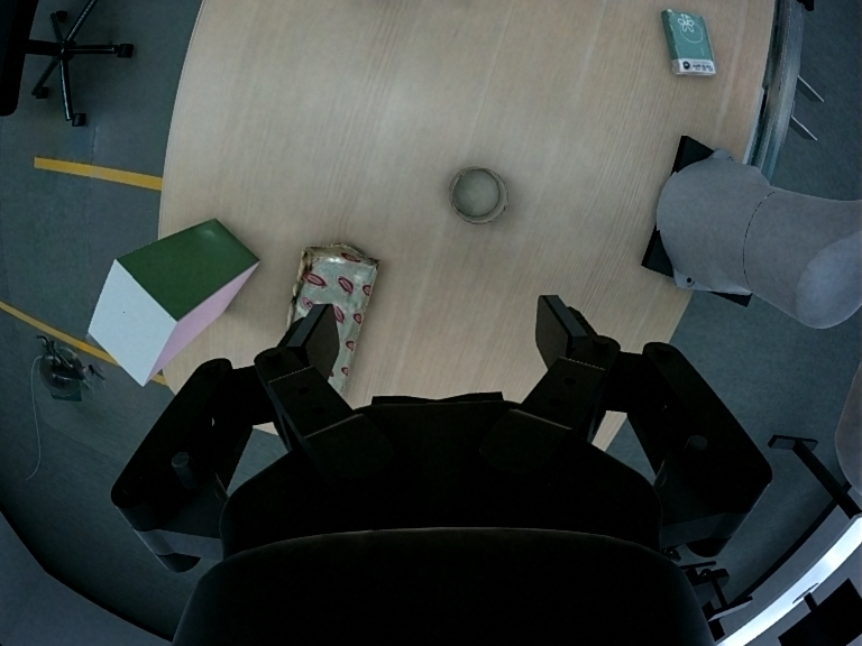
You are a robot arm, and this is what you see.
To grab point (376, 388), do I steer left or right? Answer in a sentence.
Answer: The lateral correction needed for point (376, 388) is to the left.
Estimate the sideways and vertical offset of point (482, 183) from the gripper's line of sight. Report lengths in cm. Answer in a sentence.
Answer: To point right at point (482, 183), I need to shift 5.1 cm to the right and 2.7 cm up.
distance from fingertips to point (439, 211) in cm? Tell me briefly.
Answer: Point (439, 211) is located 28.2 cm from the end effector's fingertips.
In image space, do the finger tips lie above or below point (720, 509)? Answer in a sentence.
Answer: The finger tips appear above point (720, 509) in the camera image.
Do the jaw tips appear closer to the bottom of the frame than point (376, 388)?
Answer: No.
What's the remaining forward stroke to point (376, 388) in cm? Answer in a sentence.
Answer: To be level with point (376, 388), the gripper must still advance 27.5 cm.
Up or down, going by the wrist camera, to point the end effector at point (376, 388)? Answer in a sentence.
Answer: In the wrist camera frame, the gripper points at point (376, 388) by going down.
